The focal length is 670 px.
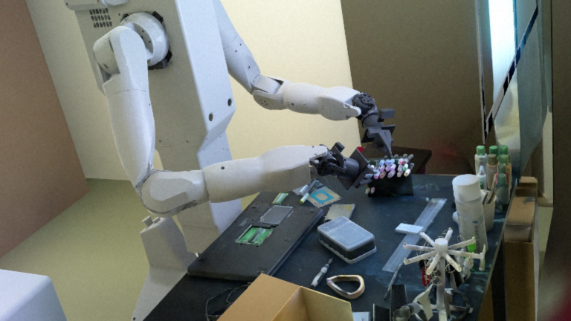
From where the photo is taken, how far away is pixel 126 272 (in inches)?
134.17

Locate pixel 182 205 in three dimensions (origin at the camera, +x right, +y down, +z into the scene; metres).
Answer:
(-0.270, 0.118, 1.750)

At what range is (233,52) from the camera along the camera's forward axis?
7.471 ft

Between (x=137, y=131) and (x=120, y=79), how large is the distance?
0.493 feet

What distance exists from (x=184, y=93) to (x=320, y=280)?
2.269 feet

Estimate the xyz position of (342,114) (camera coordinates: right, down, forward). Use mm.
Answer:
(187, -150, 2192)

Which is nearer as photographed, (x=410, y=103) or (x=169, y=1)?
(x=169, y=1)

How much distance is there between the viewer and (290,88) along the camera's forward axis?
2.336 meters

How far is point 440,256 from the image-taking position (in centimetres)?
147.5

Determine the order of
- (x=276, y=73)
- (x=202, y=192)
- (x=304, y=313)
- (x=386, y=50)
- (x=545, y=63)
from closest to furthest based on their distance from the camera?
(x=304, y=313)
(x=202, y=192)
(x=545, y=63)
(x=386, y=50)
(x=276, y=73)

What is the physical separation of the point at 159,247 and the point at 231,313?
125.9cm

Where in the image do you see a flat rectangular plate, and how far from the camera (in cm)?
(326,198), 215.0 cm

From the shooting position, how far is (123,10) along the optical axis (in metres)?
1.938

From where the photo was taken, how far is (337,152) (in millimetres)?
1914

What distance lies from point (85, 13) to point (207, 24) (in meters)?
0.368

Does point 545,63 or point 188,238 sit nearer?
point 188,238

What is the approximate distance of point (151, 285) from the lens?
2.436 m

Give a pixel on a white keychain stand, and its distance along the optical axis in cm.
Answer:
(444, 296), 148.6 cm

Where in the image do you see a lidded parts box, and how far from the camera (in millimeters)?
(352, 251), 1780 millimeters

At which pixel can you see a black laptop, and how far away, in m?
(249, 250), 1.907 m

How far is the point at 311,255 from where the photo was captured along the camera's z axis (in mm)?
1865
